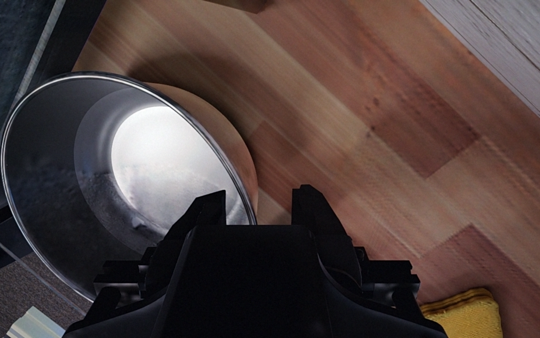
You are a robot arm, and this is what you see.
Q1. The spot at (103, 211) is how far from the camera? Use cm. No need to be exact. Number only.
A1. 20

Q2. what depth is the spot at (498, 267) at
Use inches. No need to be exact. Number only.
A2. 7

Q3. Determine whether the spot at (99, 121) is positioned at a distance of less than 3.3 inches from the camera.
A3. no

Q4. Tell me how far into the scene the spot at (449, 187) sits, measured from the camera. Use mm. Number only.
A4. 160

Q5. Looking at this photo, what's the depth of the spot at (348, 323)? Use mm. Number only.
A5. 88

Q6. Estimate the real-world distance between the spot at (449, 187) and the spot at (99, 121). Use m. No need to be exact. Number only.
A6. 0.17

